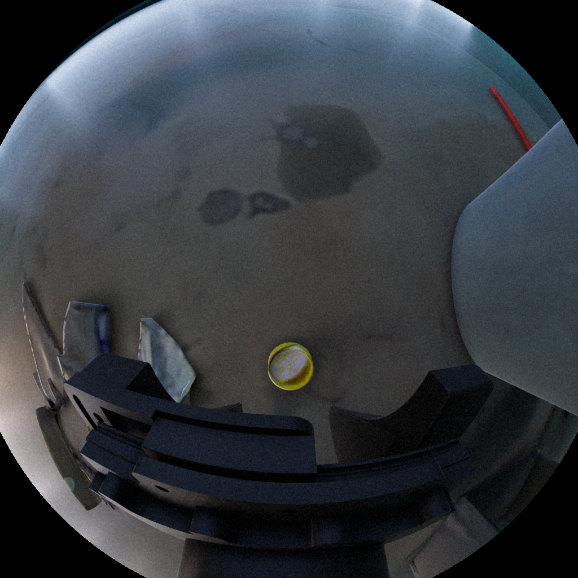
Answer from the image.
- what depth is the spot at pixel (x=512, y=346) at
(Unit: cm)
= 10.8
- Nearer to camera: the spot at pixel (x=372, y=429), or the spot at pixel (x=161, y=328)?
= spot at pixel (x=372, y=429)
- need distance the yellow cap near (x=293, y=375) to the spot at pixel (x=512, y=346)
(Unit: cm)
= 19.2
- Say the depth of the trowel near (x=48, y=357). (Unit: cm)
= 17.4
- please estimate depth for the spot at pixel (x=465, y=337)
(Unit: cm)
= 17.8
- How much farther away does the yellow cap near (x=293, y=375) sit than the spot at pixel (x=531, y=260)? (Unit: cm)
= 10.1
- Let me know the depth of the spot at pixel (x=70, y=366). (Unit: cm)
= 15.9
- How far does the spot at pixel (x=372, y=429) sit from the trowel near (x=48, y=357)? (Unit: cm)
= 39.8
